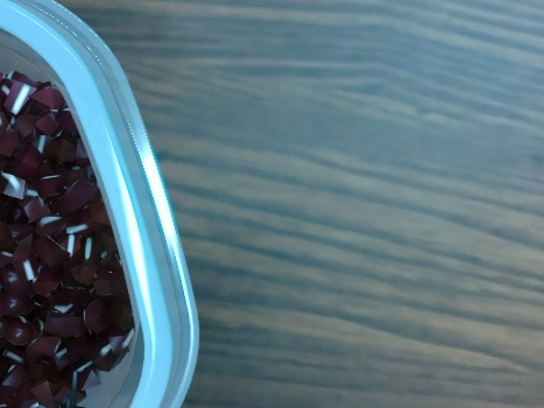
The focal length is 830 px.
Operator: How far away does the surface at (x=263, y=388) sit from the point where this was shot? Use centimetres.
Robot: 24 centimeters
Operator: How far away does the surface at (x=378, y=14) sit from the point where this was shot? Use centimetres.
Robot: 24 centimeters
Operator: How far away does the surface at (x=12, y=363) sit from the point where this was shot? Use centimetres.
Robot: 21 centimeters
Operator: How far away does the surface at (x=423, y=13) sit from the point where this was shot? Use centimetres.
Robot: 24 centimeters
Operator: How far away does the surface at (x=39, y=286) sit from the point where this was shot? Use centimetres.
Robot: 20 centimeters
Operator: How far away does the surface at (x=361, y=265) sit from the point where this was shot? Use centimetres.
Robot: 24 centimeters
